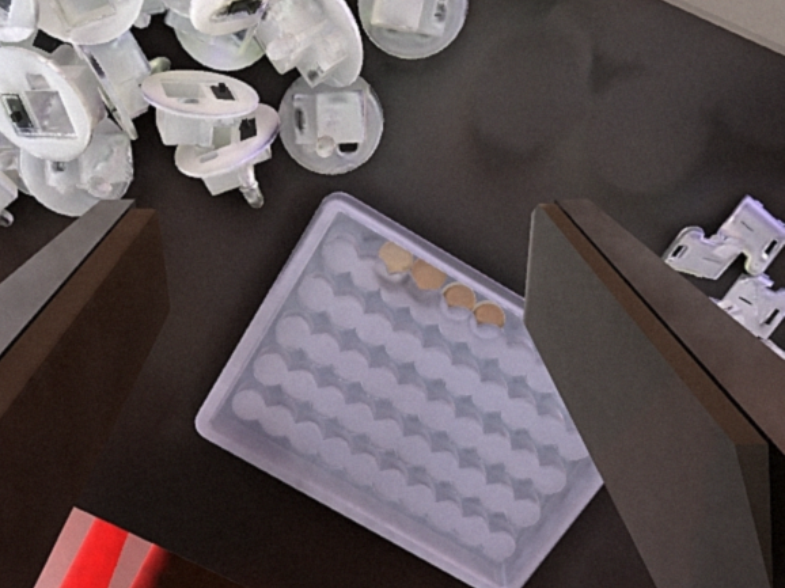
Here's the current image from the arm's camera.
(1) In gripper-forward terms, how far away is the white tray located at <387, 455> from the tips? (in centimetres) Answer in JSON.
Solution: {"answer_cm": 10.2}
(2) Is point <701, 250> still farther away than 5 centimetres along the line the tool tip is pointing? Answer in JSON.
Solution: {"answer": true}
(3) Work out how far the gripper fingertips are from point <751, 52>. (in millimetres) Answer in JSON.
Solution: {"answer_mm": 176}
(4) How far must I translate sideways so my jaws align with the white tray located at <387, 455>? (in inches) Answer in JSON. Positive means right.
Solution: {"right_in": 0.6}
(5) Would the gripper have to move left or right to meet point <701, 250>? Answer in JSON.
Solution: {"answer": "right"}
